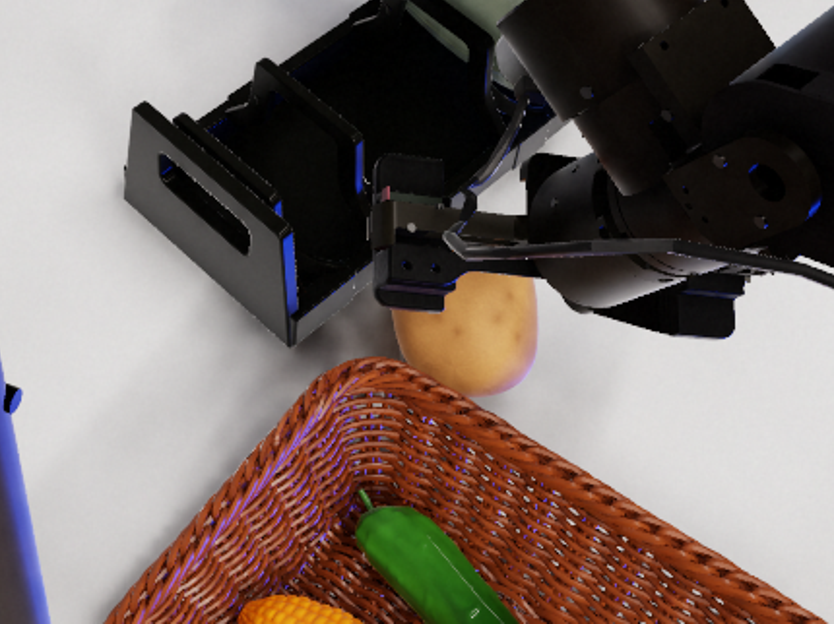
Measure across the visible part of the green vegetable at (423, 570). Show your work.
Physical span ≈ 3.1 cm
Edges: (398, 594), (454, 542)
Span in pixels = sqrt((454 - 398)^2 + (594 - 542)^2) = 76 px
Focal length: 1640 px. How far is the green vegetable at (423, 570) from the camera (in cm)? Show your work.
Depth = focal length * physical span / span in pixels = 1640 * 3.1 / 76 = 66.9 cm
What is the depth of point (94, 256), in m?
0.787
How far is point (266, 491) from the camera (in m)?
0.651
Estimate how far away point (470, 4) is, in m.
0.781
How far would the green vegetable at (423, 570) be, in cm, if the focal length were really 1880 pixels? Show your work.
Depth = focal length * physical span / span in pixels = 1880 * 3.1 / 76 = 76.7 cm
